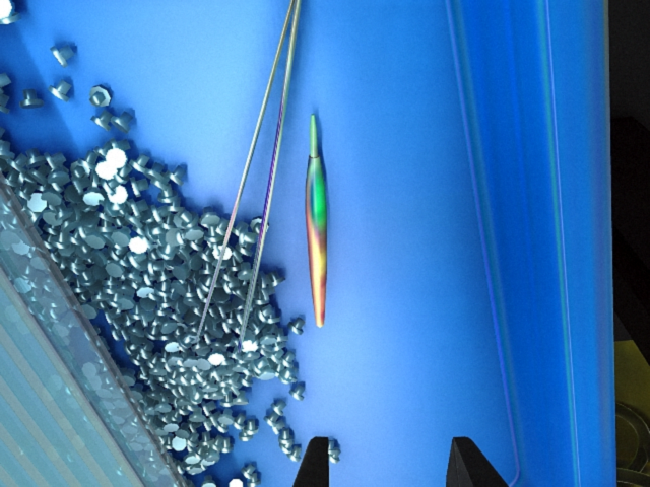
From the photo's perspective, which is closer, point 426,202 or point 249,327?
point 426,202

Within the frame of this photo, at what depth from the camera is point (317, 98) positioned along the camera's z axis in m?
0.172

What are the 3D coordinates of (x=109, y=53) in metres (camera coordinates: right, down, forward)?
(-0.059, -0.052, 0.165)

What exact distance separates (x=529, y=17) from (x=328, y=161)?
0.228ft

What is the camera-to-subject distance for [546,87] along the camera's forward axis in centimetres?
14.1

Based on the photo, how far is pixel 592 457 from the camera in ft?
0.683

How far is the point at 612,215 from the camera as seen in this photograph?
64.5 centimetres

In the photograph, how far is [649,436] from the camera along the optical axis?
138.7cm

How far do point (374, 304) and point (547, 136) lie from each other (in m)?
0.087

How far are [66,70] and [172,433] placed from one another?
5.83 inches

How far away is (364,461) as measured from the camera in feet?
0.836

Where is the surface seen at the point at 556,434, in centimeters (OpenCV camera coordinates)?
(8.1, 6.7, 21.4)

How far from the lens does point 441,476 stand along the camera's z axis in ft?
0.852

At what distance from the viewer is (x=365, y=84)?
0.556 ft

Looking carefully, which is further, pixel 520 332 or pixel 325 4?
pixel 520 332

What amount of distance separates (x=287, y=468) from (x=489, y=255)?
129 millimetres

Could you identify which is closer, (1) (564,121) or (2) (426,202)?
(1) (564,121)
